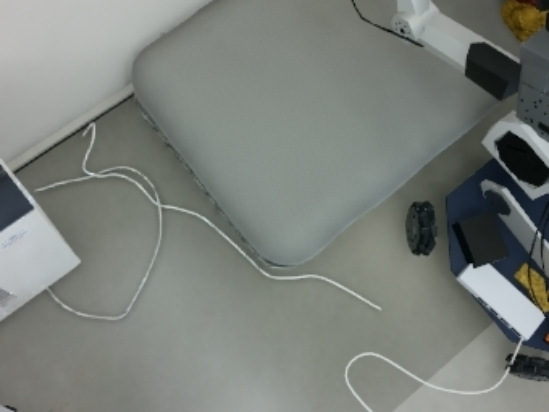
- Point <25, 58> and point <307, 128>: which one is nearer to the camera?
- point <25, 58>
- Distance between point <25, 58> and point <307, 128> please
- around 0.66 meters
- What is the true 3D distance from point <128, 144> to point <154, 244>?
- around 0.29 meters
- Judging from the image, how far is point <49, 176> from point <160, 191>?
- around 0.30 meters
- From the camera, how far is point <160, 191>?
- around 2.04 meters
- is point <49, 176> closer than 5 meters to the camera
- yes
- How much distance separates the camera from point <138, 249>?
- around 1.99 meters
